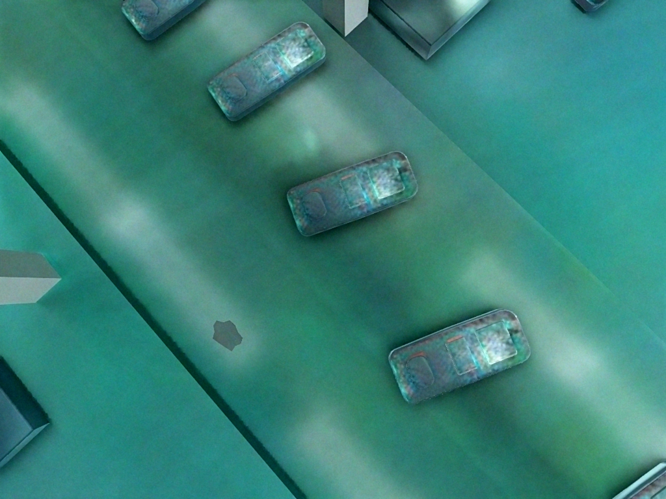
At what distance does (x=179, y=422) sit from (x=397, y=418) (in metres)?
0.189

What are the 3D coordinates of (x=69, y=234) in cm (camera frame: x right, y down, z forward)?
(-24.6, -1.4, 31.2)

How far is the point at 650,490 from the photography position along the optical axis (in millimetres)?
267

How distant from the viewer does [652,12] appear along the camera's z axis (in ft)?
1.096

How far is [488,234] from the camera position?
1.004 ft

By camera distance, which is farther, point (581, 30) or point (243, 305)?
point (581, 30)

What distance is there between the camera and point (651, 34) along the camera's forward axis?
33.2 cm

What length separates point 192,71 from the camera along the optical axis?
0.336 meters

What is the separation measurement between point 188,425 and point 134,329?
9.6 centimetres

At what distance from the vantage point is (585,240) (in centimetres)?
31.3

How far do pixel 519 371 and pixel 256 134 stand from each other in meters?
0.324

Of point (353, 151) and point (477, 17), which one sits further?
point (477, 17)

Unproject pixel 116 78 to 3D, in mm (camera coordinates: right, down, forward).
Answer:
(-218, -173, 338)

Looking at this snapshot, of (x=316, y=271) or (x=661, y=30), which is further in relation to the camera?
(x=661, y=30)

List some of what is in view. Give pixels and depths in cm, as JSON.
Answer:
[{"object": "phone", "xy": [234, 83], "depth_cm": 31.7}]

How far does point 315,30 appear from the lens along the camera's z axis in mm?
335

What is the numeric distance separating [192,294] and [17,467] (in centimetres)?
20.7

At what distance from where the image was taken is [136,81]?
337mm
